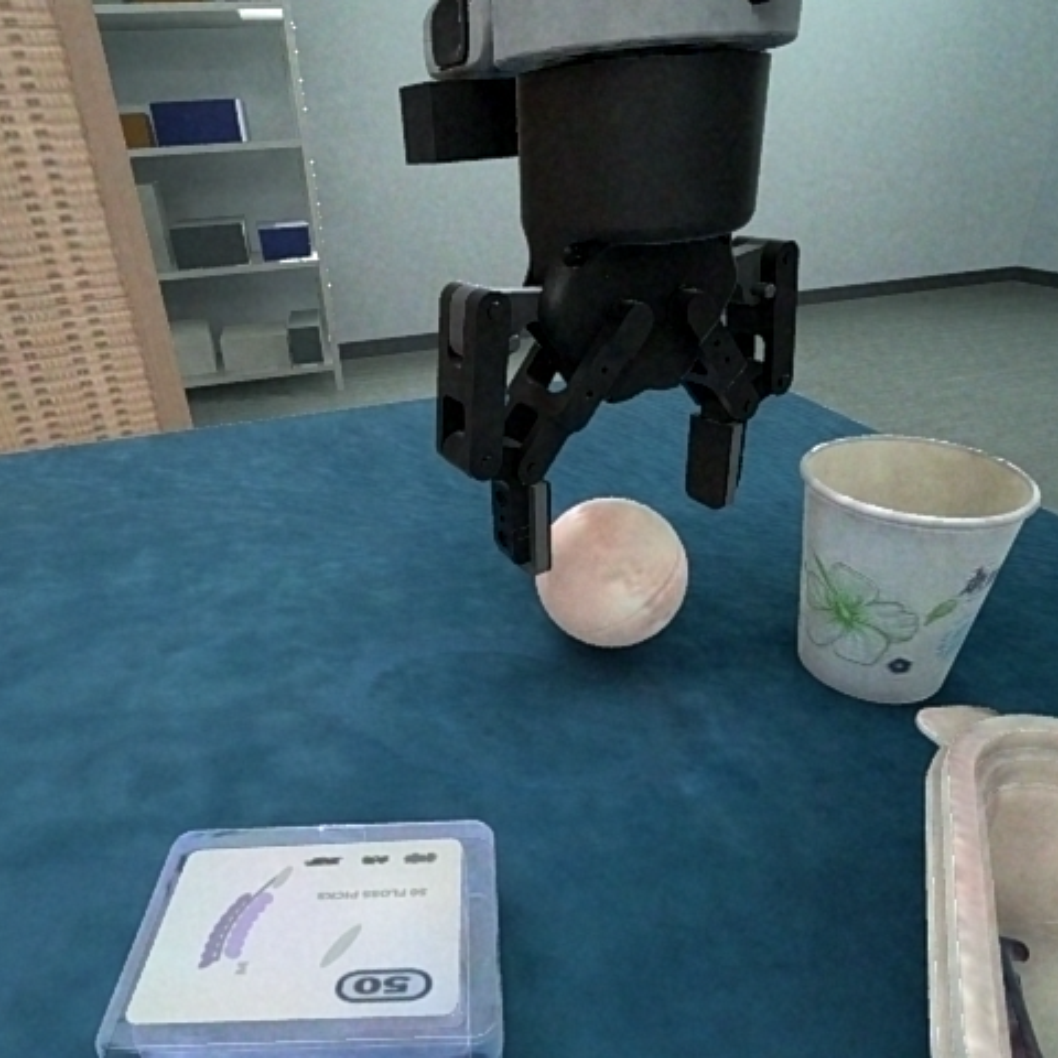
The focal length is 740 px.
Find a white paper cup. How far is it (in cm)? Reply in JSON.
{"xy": [929, 547], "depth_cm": 23.7}
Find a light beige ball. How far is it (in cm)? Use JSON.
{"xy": [596, 598], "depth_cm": 28.4}
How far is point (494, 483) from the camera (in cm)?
26.3
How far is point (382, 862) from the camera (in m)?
0.193
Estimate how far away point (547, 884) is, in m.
0.219
